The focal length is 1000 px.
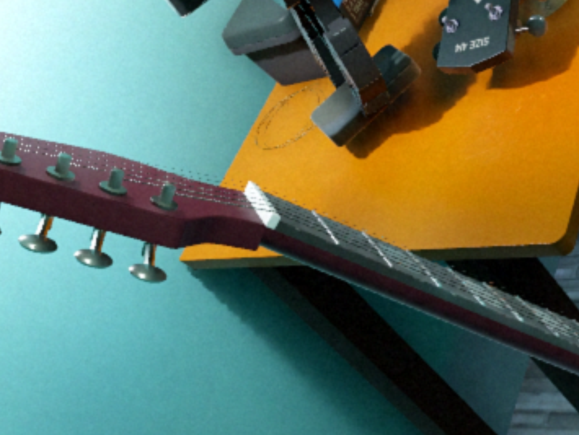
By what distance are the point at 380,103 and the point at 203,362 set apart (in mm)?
333

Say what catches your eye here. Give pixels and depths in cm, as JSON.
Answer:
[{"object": "dark red electric guitar", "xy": [83, 194], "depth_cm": 43.3}, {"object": "acoustic guitar", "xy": [473, 12], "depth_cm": 84.6}]

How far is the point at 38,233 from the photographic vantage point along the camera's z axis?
0.424m

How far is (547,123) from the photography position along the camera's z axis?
0.793m

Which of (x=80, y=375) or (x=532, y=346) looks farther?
(x=80, y=375)

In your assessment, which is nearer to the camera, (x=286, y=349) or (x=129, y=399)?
(x=129, y=399)

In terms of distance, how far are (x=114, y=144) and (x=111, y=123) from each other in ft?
0.069

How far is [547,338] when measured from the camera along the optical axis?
21.69 inches

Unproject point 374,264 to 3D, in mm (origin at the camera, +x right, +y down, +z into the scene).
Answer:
(42, 24, 500)

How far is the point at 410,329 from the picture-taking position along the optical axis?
1273 mm

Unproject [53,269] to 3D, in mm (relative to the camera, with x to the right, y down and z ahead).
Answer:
(-215, 47, 915)

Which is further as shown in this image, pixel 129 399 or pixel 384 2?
pixel 384 2

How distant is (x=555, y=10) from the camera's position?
34.63 inches

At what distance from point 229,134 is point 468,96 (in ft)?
0.983

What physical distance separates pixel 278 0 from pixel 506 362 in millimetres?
760

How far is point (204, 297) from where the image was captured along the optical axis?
1038 millimetres

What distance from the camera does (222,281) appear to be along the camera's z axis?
105.7cm

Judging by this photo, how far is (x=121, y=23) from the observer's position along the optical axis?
3.238 ft
